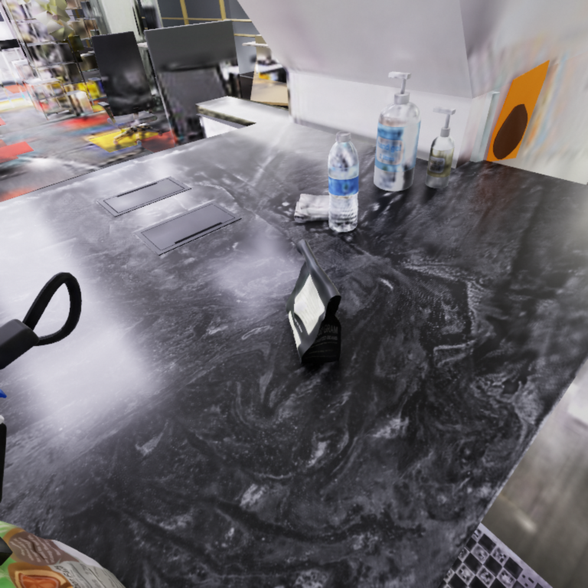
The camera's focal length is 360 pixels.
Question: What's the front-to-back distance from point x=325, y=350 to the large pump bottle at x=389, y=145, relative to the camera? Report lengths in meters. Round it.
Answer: Roughly 0.35 m farther from the camera.

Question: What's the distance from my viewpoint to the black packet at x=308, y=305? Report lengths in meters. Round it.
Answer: Its depth is about 0.54 m.

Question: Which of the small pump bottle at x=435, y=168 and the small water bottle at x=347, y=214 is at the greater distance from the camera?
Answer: The small pump bottle is more distant.

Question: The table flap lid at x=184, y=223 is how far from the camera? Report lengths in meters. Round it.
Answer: Roughly 0.89 m from the viewpoint.

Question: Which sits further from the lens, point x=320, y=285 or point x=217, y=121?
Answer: I think point x=217, y=121.

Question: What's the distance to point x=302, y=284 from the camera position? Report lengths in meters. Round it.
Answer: Close to 0.56 m.

